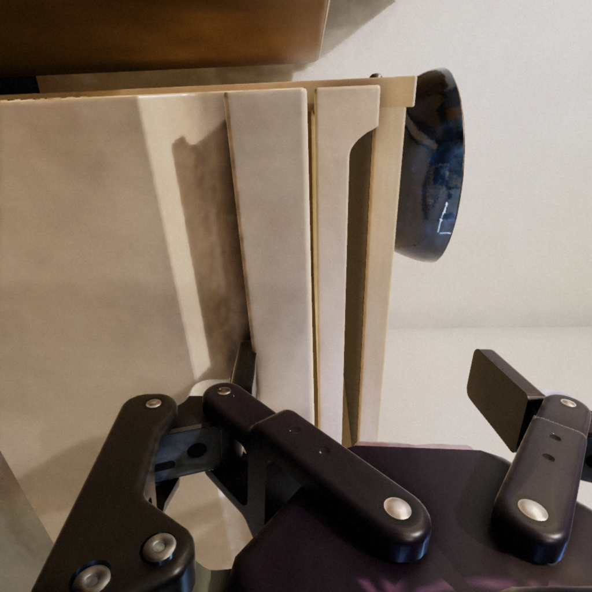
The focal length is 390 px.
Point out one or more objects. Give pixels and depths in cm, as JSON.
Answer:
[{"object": "wooden panel", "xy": [336, 134], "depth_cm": 23.6}]

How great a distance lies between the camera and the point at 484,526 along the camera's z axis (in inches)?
2.89

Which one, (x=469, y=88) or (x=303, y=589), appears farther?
(x=469, y=88)

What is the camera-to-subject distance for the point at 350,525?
2.76 inches

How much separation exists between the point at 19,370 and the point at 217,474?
0.095m

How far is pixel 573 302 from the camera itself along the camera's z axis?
3.041ft

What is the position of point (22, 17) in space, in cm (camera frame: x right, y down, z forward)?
(-28.0, -28.5, 39.7)

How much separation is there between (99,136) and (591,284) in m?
1.094

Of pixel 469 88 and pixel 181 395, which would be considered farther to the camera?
pixel 469 88

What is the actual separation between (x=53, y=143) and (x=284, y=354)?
96mm

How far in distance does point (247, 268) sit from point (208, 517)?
13.6 cm

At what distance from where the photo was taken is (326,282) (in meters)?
0.283

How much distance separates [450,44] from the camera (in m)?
0.734

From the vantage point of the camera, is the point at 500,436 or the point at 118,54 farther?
the point at 118,54

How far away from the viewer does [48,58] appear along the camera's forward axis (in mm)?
596

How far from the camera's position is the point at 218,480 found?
10.8 cm

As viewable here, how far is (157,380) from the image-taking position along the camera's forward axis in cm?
14.9

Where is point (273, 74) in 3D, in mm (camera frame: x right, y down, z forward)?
(-45, -434, 763)
